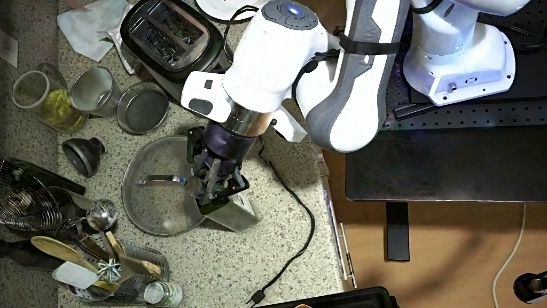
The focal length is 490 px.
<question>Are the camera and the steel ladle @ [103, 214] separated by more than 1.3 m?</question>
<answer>No.</answer>
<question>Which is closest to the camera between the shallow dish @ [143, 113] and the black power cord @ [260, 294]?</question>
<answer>The black power cord.</answer>
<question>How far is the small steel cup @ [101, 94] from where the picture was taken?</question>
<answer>Roughly 1.213 m.</answer>
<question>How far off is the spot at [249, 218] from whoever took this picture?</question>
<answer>Roughly 0.962 m.</answer>
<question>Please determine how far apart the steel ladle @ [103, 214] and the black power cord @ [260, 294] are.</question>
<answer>Roughly 0.335 m.</answer>
